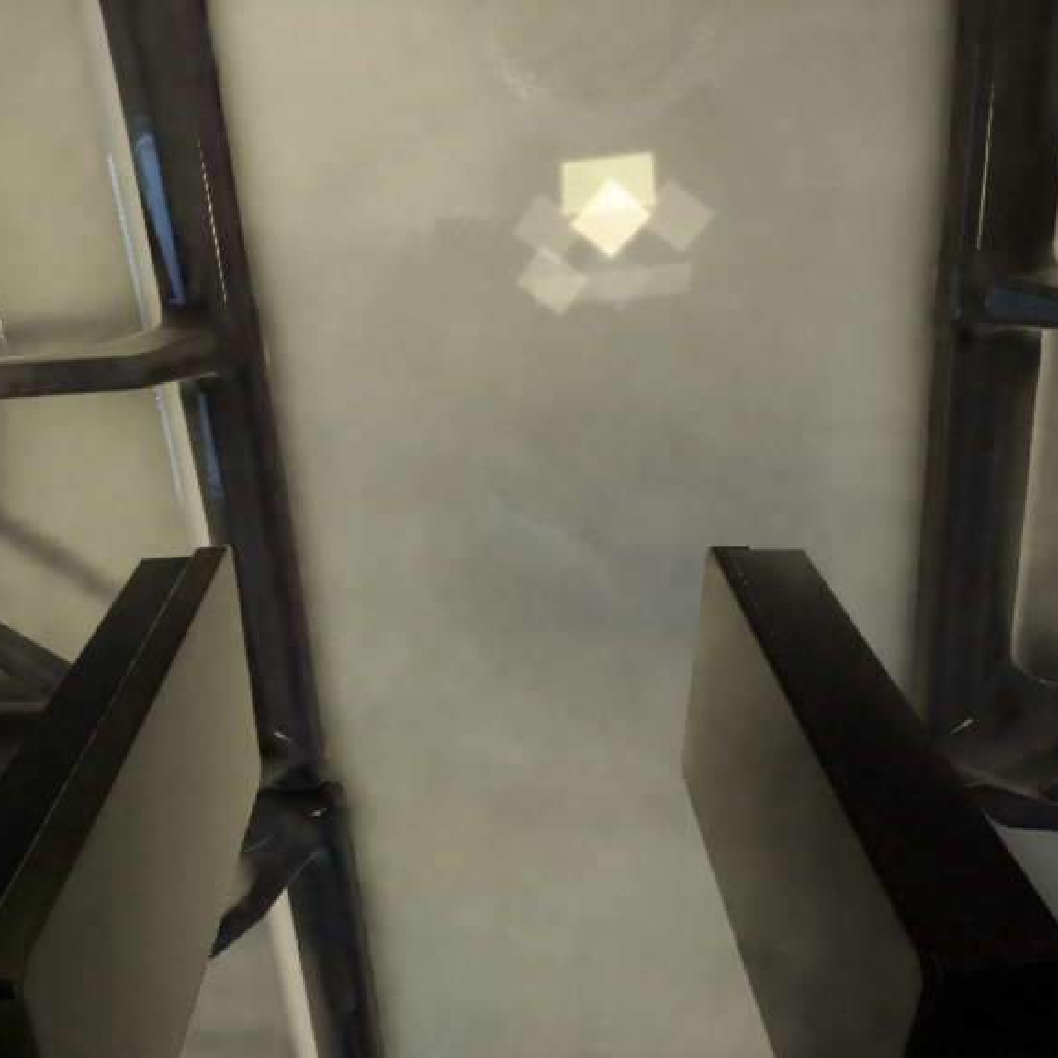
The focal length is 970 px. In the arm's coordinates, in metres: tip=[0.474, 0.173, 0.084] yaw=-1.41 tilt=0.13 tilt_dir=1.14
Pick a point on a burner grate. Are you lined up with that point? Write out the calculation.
Burner grate: at (179, 125)
Where the gripper would land: (536, 328)
Error right in the image: about -0.070 m
Error up in the image: about 0.040 m
Image right, in the arm's axes = (cos(yaw), sin(yaw)) = (cos(-1.41), sin(-1.41)) = (0.160, -0.987)
Image up, in the arm's axes = (-sin(yaw), cos(yaw)) = (0.987, 0.160)
Move = error right * image right + error up * image up = -0.070 * (0.160, -0.987) + 0.040 * (0.987, 0.160) = (0.028, 0.075) m
Target = tip + move = (0.474, 0.173) + (0.028, 0.075) = (0.502, 0.248) m
Distance to move = sqrt(0.028^2 + 0.075^2) = 0.080 m
Lined up (within 0.02 m)? 0.080 >= 0.02, so no
